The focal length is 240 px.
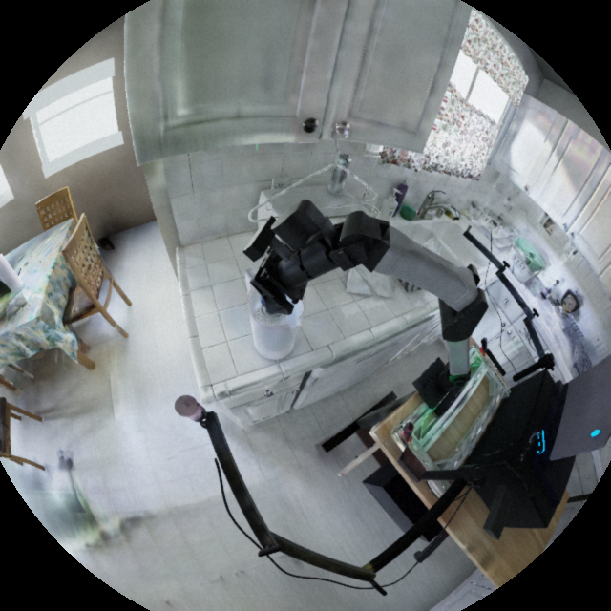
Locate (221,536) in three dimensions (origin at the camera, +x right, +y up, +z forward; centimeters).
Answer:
(-49.1, -135.6, 85.0)

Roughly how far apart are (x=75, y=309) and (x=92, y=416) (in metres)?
0.768

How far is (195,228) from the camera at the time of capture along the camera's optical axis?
816mm

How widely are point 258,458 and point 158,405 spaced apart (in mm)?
736

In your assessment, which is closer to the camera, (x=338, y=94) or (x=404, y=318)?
(x=338, y=94)

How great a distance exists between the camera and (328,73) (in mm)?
310

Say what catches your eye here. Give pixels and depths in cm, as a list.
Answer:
- dining chair (80,309): 105.1 cm

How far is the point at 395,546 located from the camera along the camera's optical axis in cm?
26.3

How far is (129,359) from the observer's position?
1381 mm

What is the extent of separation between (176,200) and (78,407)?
1717 millimetres

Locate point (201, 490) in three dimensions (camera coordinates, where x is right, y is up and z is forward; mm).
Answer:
(-617, -1101, 1008)

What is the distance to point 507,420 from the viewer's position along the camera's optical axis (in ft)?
1.658

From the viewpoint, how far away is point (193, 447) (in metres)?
1.157

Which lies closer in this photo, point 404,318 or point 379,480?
point 404,318

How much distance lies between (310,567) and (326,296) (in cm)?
161.2

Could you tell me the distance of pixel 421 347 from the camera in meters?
1.821

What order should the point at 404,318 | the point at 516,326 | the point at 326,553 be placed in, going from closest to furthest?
1. the point at 404,318
2. the point at 326,553
3. the point at 516,326

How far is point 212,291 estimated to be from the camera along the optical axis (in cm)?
74.4
